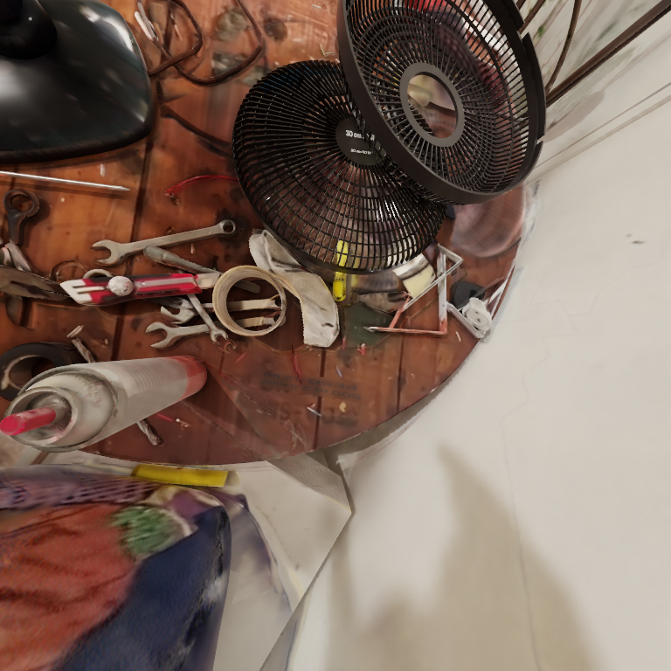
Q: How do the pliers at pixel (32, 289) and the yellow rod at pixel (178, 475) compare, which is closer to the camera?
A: The pliers.
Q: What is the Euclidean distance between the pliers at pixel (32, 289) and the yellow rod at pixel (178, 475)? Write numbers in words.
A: Two hundred eighty-five millimetres.
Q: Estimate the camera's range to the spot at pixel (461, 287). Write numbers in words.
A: Three hundred eighty-six millimetres.
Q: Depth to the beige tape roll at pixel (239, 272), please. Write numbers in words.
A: Two hundred fifty-five millimetres.
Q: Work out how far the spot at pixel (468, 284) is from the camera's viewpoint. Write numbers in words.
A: Three hundred ninety millimetres.
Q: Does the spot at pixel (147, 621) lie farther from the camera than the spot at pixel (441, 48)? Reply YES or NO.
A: NO.
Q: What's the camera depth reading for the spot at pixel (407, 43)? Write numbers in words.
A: Three hundred two millimetres.
